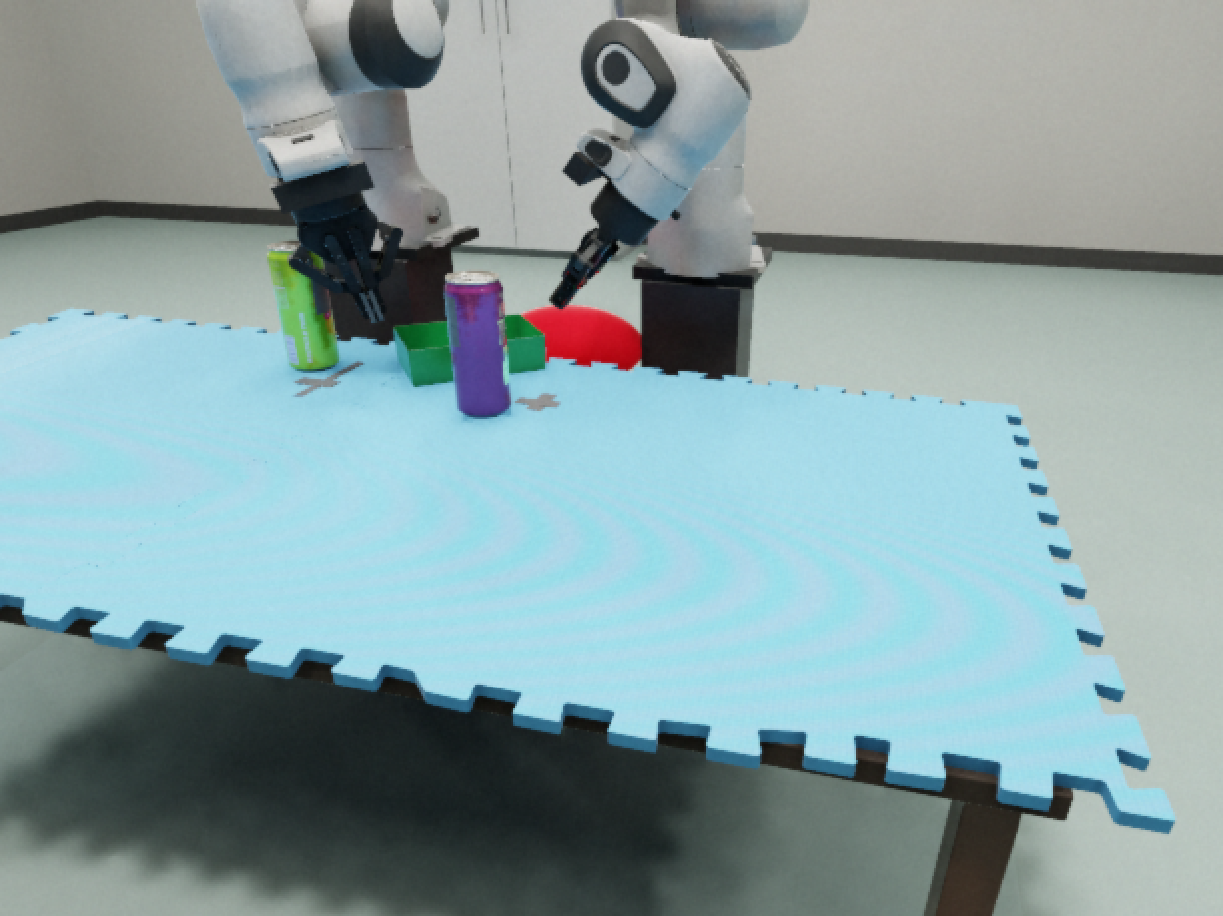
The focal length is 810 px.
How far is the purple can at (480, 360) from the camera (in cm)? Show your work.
Real size ~ 15.3 cm
Edge pixels: (471, 271), (486, 419)
Apparent size = sqrt((486 - 471)**2 + (419 - 271)**2) = 149 px
Depth = focal length * real size / apparent size = 810 * 15.3 / 149 = 83.2 cm
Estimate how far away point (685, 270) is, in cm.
111.2
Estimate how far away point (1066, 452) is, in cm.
177.0
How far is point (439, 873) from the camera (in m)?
0.83
